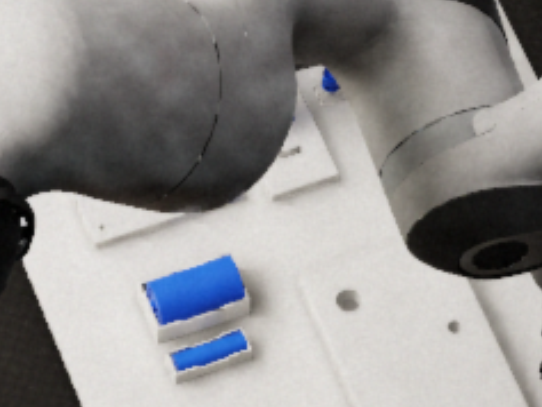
Seen from the camera, the large blue cylinder at 220,284 lies at a depth of 2.35 m.
By my estimate, the narrow blue cylinder at 202,360 is 2.34 m from the camera.
The extra depth of the point at 371,328 over the point at 238,188 is 0.55 m.
The point at 419,124 is at a depth of 1.95 m.
The point at 431,387 sits 2.33 m from the camera.
The point at 275,366 lies at roughly 2.35 m from the camera.
Looking through the camera, the point at 465,152 is about 1.94 m away.
The range from the camera to the point at 287,302 is 2.38 m.
